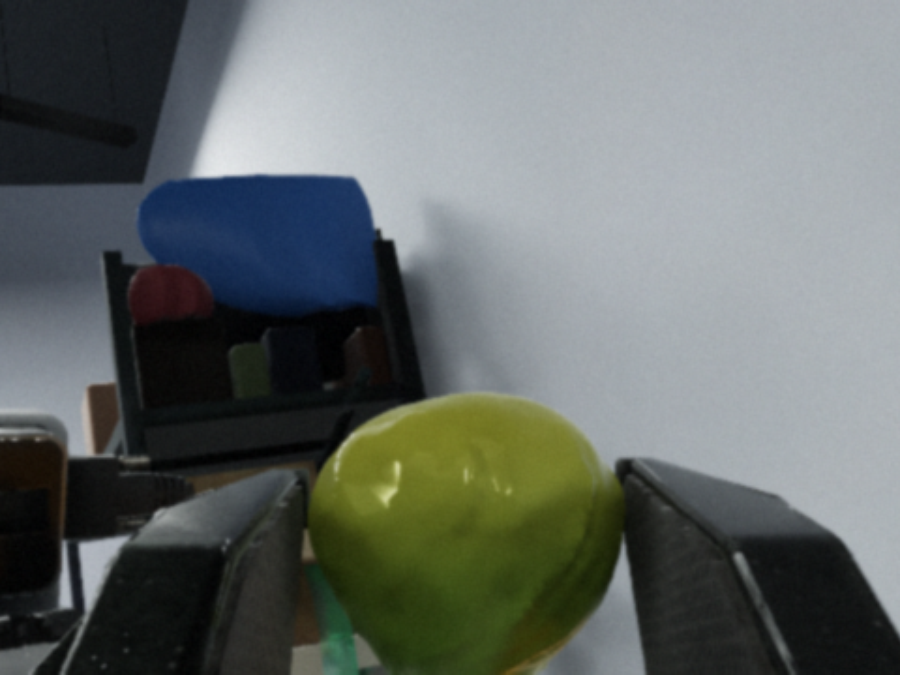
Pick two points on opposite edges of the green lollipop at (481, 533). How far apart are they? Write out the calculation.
True span ≈ 2.5 cm
Edges: (307, 533), (622, 533)
Span in the image = 622 - 307 = 315 px
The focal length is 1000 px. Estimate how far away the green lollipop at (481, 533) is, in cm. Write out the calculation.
Depth = focal length * true span / span in the image = 1000 * 2.5 / 315 = 7.9 cm
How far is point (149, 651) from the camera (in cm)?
5.2
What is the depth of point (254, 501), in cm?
7.5
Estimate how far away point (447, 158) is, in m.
1.682
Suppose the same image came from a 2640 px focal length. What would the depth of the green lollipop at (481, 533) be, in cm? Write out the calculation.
Depth = focal length * true span / span in the image = 2640 * 2.5 / 315 = 21.0 cm
